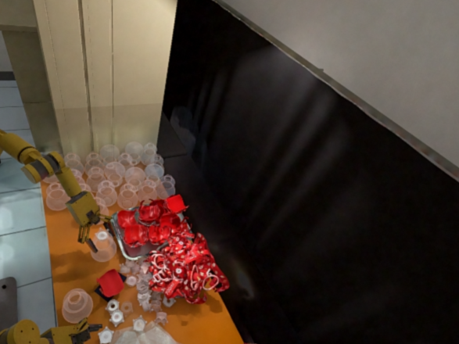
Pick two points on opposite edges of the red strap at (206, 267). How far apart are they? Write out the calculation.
Physical size ≈ 21.4 cm
Opposite edges: (193, 243), (219, 291)
Size in the image = √((219 − 193)² + (291 − 243)²) = 55 px
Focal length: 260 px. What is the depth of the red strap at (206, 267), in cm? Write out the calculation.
Depth = focal length × physical size ÷ size in the image = 260 × 21.4 ÷ 55 = 101.2 cm
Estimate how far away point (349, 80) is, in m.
0.79
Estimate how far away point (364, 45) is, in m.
0.73
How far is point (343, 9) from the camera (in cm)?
76.8
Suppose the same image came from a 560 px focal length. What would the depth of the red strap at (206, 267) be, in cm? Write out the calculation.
Depth = focal length × physical size ÷ size in the image = 560 × 21.4 ÷ 55 = 217.9 cm
